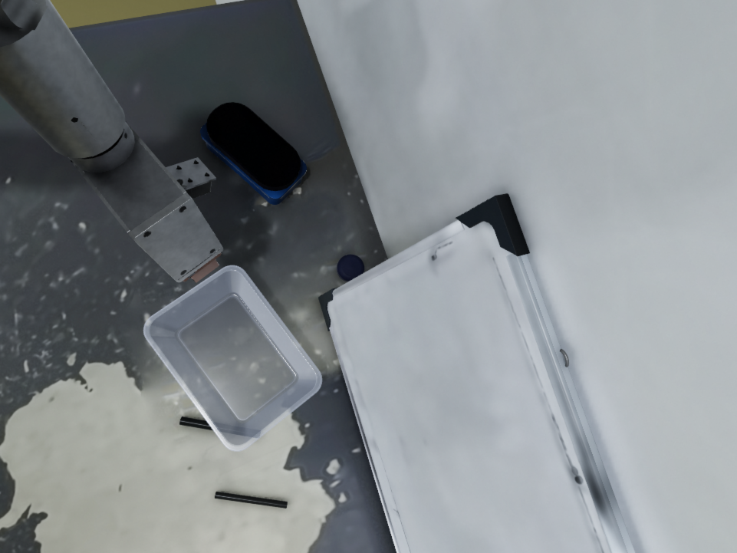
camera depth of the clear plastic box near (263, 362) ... 54.8 cm
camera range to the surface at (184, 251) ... 34.3 cm
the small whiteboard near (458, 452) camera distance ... 40.3 cm
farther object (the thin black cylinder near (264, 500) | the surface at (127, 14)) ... the surface at (127, 14)
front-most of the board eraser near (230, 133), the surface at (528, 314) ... the surface at (528, 314)
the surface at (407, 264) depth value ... 41.1 cm
